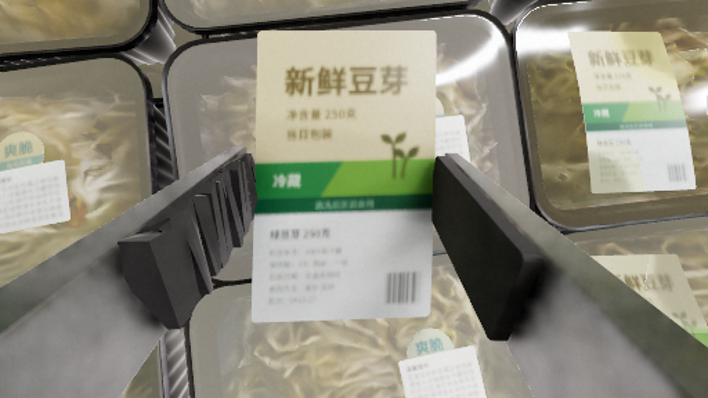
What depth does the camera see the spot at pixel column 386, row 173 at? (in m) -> 0.082 m.
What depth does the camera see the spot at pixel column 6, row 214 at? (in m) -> 0.129 m.
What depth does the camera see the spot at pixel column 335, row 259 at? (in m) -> 0.082 m.
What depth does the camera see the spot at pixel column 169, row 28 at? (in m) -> 0.178 m.
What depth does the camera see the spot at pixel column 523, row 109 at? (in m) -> 0.145 m.
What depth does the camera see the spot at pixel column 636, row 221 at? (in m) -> 0.144 m.
